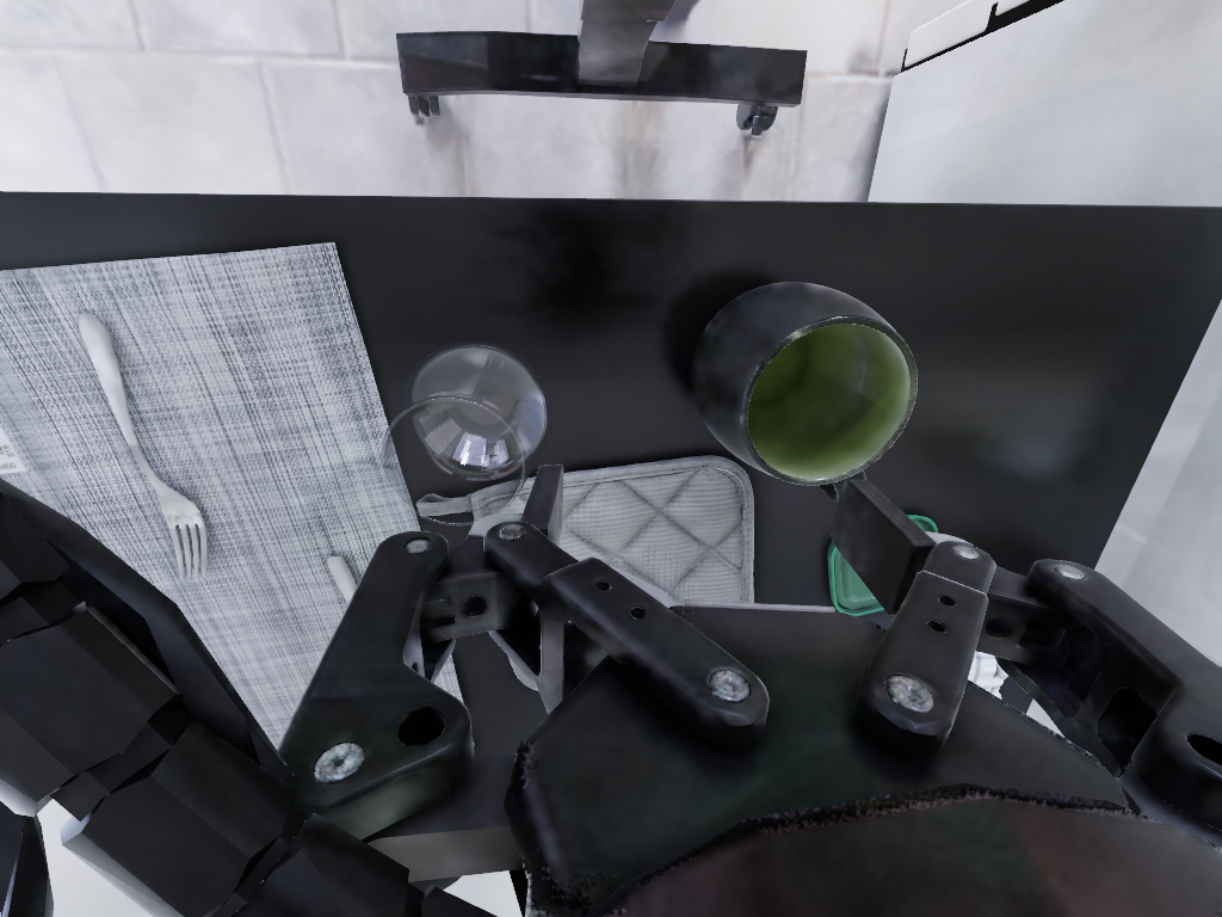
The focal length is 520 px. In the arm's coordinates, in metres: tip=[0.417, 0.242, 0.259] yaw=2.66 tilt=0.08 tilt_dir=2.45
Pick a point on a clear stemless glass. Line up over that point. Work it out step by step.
Clear stemless glass: at (467, 417)
Spot straight below the gripper: (628, 353)
Gap right in the picture ~ -0.106 m
Gap up in the picture ~ -0.045 m
Picture right, in the arm's axes = (cos(yaw), sin(yaw)) = (cos(2.66), sin(2.66)) = (-0.886, 0.463)
Picture up, in the arm's axes = (-sin(yaw), cos(yaw)) = (-0.463, -0.886)
Move = gap right * picture right + gap up * picture up = -0.106 * (-0.886, 0.463) + (-0.045) * (-0.463, -0.886) = (0.115, -0.009) m
Goal = tip + move = (0.417, 0.242) + (0.115, -0.009) = (0.532, 0.233) m
Length of the move = sqrt(0.115**2 + (-0.009)**2) = 0.115 m
Lined up to begin with (within 0.02 m)? 0.115 >= 0.02, so no
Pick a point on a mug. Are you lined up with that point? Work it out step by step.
Mug: at (821, 412)
Spot straight below the gripper: (628, 353)
Gap right in the picture ~ 0.123 m
Gap up in the picture ~ -0.025 m
Picture right, in the arm's axes = (cos(yaw), sin(yaw)) = (cos(2.66), sin(2.66)) = (-0.886, 0.463)
Picture up, in the arm's axes = (-sin(yaw), cos(yaw)) = (-0.463, -0.886)
Move = gap right * picture right + gap up * picture up = 0.123 * (-0.886, 0.463) + (-0.025) * (-0.463, -0.886) = (-0.097, 0.079) m
Goal = tip + move = (0.417, 0.242) + (-0.097, 0.079) = (0.320, 0.321) m
Length of the move = sqrt((-0.097)**2 + 0.079**2) = 0.125 m
Lined up (within 0.02 m)? 0.125 >= 0.02, so no
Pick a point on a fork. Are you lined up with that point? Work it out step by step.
Fork: at (185, 511)
Spot straight below the gripper: (628, 353)
Gap right in the picture ~ -0.302 m
Gap up in the picture ~ -0.120 m
Picture right, in the arm's axes = (cos(yaw), sin(yaw)) = (cos(2.66), sin(2.66)) = (-0.886, 0.463)
Picture up, in the arm's axes = (-sin(yaw), cos(yaw)) = (-0.463, -0.886)
Move = gap right * picture right + gap up * picture up = -0.302 * (-0.886, 0.463) + (-0.120) * (-0.463, -0.886) = (0.323, -0.034) m
Goal = tip + move = (0.417, 0.242) + (0.323, -0.034) = (0.740, 0.208) m
Length of the move = sqrt(0.323**2 + (-0.034)**2) = 0.325 m
Lined up (within 0.02 m)? 0.325 >= 0.02, so no
